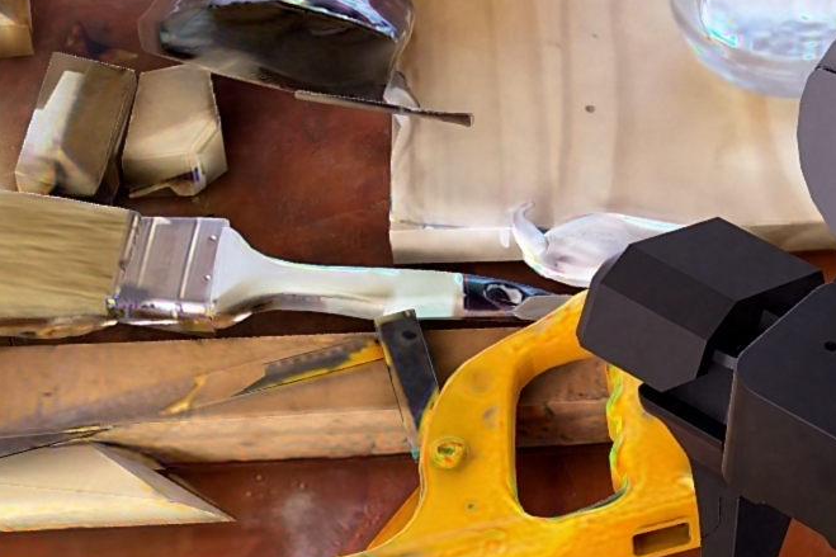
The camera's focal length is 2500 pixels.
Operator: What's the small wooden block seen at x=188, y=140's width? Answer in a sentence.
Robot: To fit around the small wooden block seen at x=188, y=140, the fingers should spread 3.8 cm.
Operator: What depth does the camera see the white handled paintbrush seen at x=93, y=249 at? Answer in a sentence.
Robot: The distance from the camera to the white handled paintbrush seen at x=93, y=249 comes out to 92.0 cm.
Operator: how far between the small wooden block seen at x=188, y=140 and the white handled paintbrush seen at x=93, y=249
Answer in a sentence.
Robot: The distance of the small wooden block seen at x=188, y=140 from the white handled paintbrush seen at x=93, y=249 is about 7.5 cm.
